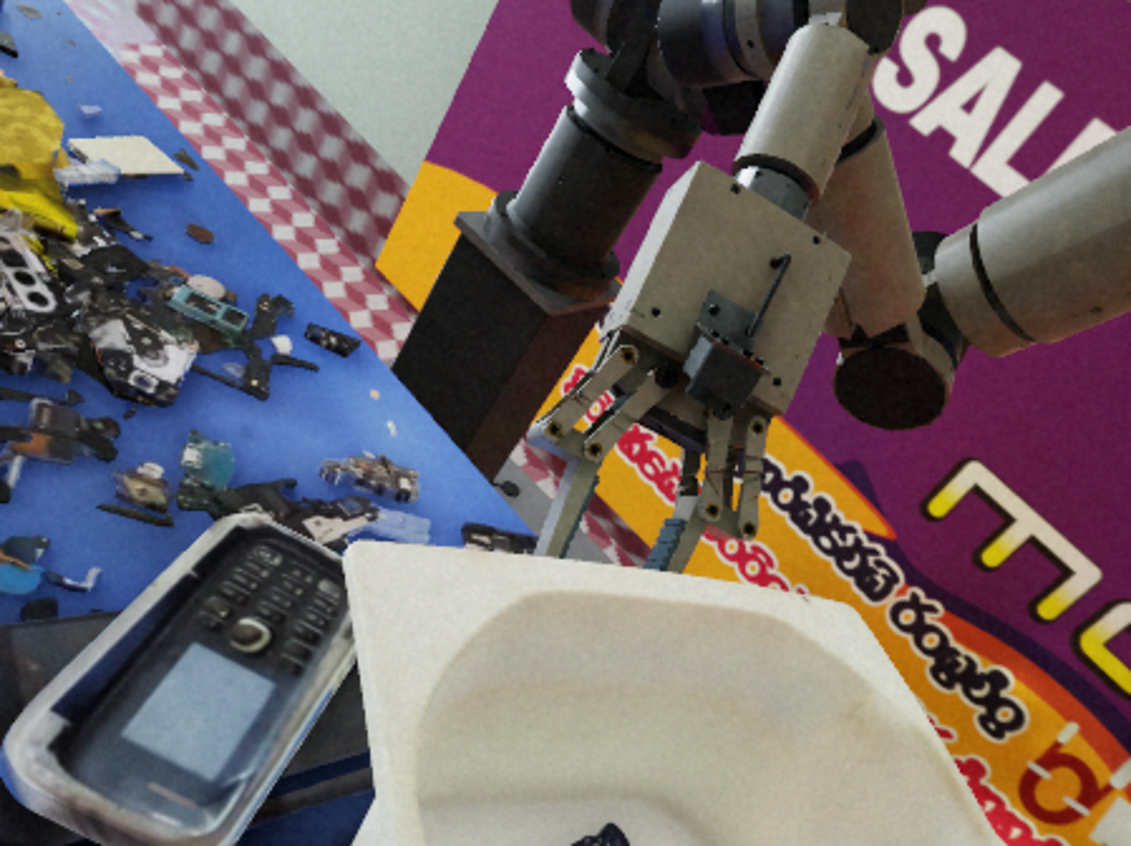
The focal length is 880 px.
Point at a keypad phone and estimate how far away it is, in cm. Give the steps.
Position in the image: (197, 658)
Edges: (88, 838), (291, 529)
Size in pixels = sqrt((291 - 88)**2 + (838 - 529)**2) = 370 px
Actual size ~ 11.9 cm
Depth = focal length * actual size / size in pixels = 880 * 11.9 / 370 = 28.3 cm
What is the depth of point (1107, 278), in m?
0.496
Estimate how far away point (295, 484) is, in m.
0.368
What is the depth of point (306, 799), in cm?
27.8
